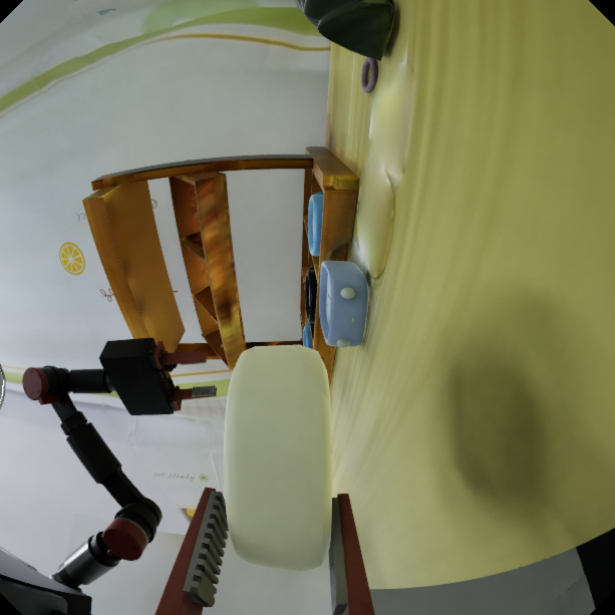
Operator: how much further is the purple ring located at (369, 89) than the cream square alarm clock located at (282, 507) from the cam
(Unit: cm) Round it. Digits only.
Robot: 15
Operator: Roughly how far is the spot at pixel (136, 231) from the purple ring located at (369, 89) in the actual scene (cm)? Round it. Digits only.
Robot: 42
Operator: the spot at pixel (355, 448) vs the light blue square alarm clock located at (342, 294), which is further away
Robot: spot at pixel (355, 448)
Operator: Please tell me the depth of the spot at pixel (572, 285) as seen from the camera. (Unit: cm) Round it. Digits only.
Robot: 7
